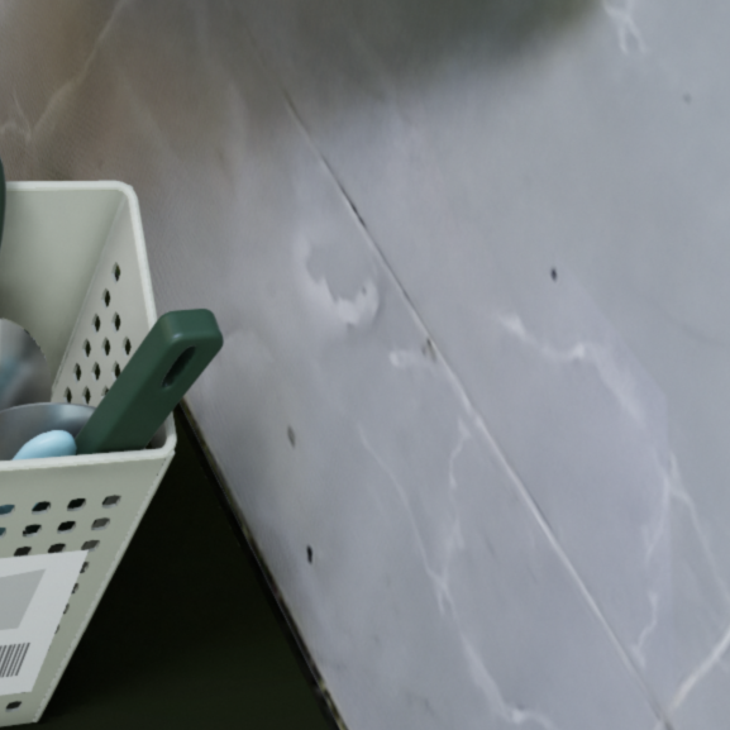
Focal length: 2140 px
pixel (38, 681) depth estimate: 66 cm.
depth of the green handled kitchen knife at (137, 394): 57 cm.
pixel (161, 582) to the green handled kitchen knife at (137, 394) dist: 18 cm.
nearer item, pixel (161, 582) vs pixel (114, 300): Pixel (114, 300).
pixel (90, 210) depth estimate: 62 cm.
